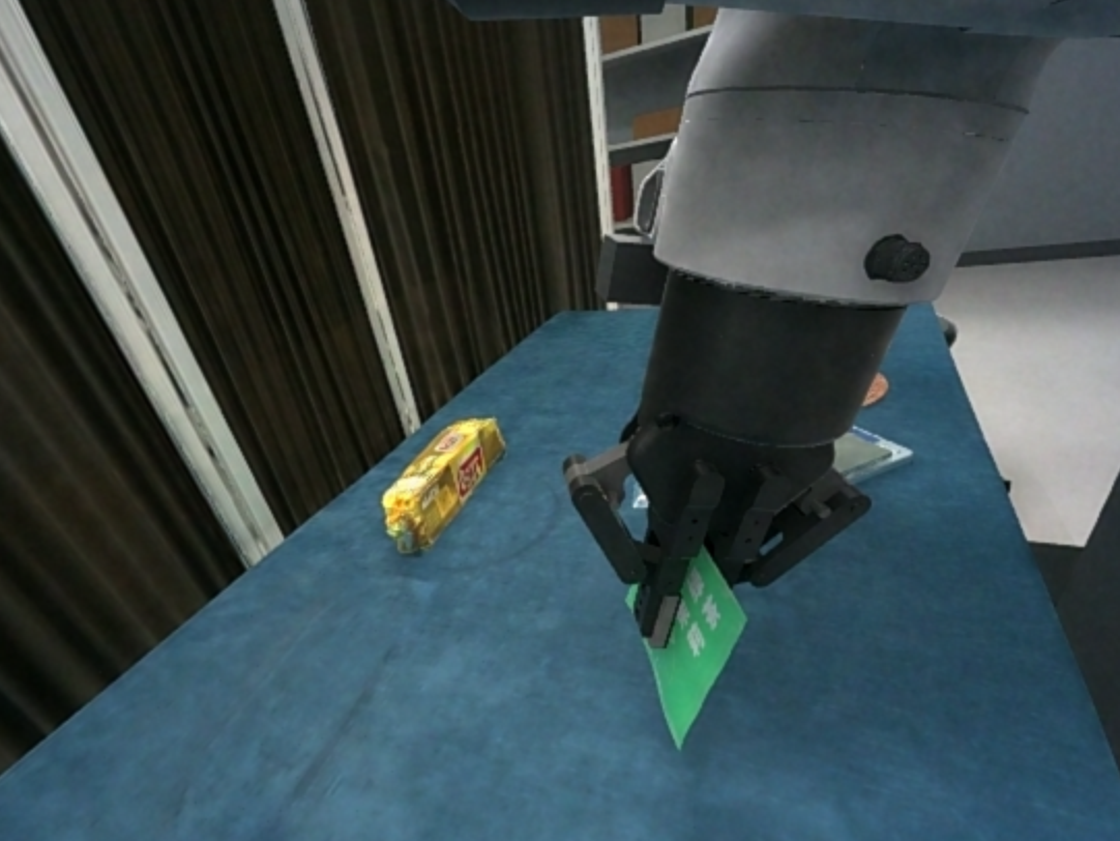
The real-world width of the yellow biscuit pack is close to sixty-six millimetres.
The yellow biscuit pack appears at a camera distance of five hundred ten millimetres.
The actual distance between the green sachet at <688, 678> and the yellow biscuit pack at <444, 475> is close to three hundred eighteen millimetres.
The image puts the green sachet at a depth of two hundred thirty-seven millimetres.
